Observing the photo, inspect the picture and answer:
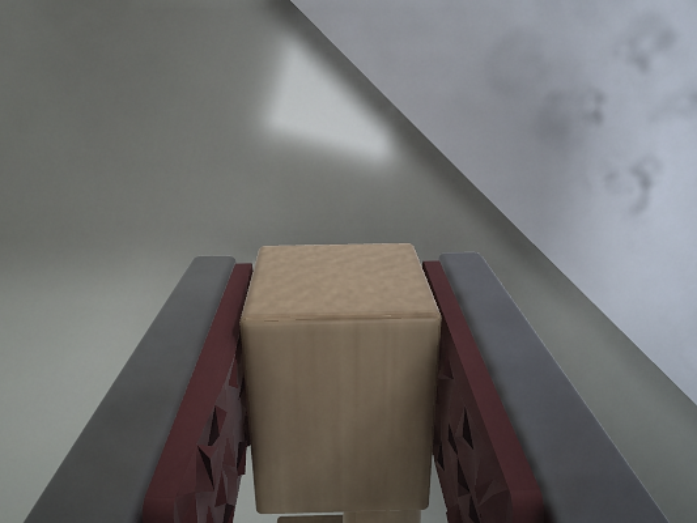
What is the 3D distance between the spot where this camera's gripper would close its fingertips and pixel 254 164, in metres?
0.052

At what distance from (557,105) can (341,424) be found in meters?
0.085

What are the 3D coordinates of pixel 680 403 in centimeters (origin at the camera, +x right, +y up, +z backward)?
(8.4, -3.6, -15.0)

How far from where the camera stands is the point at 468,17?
0.109 metres

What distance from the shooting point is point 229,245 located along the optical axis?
123mm

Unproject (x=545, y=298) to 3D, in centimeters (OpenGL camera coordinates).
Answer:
(4.5, -0.9, -13.5)

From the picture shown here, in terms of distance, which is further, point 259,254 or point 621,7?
point 621,7

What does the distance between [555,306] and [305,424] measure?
0.092 meters

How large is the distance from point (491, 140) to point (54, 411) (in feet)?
0.370

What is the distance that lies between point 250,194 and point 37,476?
8.7 centimetres

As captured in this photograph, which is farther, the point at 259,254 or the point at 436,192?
the point at 436,192

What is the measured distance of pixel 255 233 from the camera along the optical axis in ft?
0.401

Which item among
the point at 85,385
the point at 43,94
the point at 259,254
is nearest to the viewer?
the point at 259,254

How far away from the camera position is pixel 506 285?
0.436ft

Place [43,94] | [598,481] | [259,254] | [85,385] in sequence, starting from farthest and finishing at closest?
[85,385] → [43,94] → [259,254] → [598,481]

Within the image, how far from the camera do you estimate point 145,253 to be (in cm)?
12.1

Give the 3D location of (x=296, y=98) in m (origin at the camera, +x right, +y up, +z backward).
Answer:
(-0.010, 0.031, -0.113)

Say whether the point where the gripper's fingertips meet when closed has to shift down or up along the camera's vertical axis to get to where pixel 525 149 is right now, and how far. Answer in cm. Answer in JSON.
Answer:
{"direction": "up", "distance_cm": 3.0}

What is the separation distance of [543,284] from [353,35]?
69 mm

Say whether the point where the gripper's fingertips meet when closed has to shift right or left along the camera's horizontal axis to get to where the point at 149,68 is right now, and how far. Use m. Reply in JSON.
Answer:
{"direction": "left", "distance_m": 0.036}

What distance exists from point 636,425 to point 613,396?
1.2cm

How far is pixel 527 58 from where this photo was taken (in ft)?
0.370

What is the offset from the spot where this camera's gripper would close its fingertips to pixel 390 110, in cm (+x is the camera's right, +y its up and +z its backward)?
(1.0, 3.7, -4.0)

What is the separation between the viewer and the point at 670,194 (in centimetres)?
12.6

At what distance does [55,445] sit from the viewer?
0.445ft

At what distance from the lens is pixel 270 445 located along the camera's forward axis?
6.1 cm

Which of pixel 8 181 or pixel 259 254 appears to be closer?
pixel 259 254
